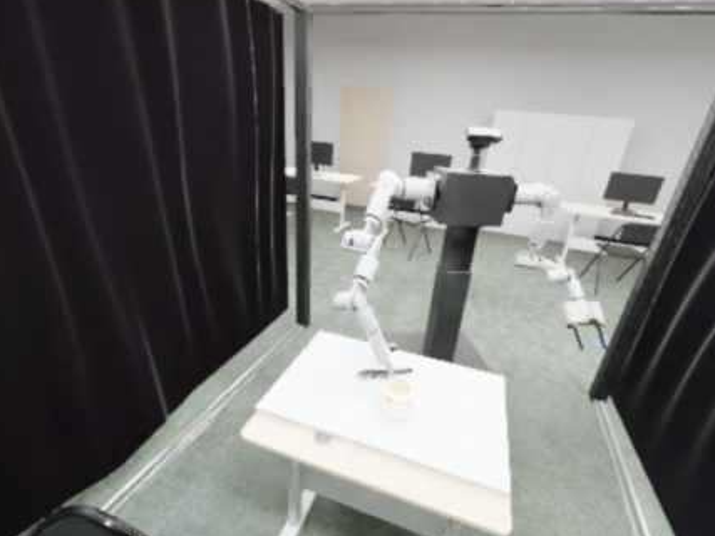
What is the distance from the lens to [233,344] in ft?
7.290

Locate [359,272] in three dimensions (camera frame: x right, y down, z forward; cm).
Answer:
(0.8, 1.8, 124.1)

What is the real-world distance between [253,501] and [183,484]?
32.8cm

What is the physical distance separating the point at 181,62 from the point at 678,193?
2398 mm

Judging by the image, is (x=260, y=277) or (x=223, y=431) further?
(x=260, y=277)

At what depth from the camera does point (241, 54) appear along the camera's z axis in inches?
73.12

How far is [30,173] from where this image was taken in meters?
1.147

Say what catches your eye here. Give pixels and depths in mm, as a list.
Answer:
- cream ribbed cup (396, 406): 1095 mm

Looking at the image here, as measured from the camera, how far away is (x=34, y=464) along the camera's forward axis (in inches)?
49.07

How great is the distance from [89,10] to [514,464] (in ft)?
8.306

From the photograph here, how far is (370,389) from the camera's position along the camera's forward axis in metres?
1.246

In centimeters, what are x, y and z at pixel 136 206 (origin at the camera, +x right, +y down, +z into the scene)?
(-91.0, -24.8, 146.9)

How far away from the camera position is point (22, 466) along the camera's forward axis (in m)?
1.219

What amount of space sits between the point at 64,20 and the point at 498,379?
6.320 feet

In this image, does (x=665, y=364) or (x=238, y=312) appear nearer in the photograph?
(x=665, y=364)

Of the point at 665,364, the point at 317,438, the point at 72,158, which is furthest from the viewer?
the point at 665,364

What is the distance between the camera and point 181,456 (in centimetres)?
165.3

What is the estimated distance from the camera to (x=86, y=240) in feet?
4.220
